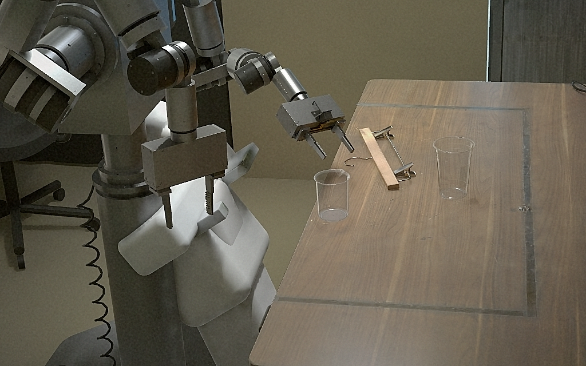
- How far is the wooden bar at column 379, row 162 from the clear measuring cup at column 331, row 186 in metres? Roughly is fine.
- ~0.3 metres
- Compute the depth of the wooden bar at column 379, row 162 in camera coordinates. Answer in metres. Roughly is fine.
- ~2.5 metres
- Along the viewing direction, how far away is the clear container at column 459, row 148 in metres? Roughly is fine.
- ~2.4 metres
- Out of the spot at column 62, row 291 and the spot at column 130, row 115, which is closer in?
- the spot at column 130, row 115
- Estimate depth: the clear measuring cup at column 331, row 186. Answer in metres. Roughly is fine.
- ~2.2 metres
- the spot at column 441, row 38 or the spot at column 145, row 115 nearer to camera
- the spot at column 145, row 115
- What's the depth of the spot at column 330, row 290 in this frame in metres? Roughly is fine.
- ~2.0 metres
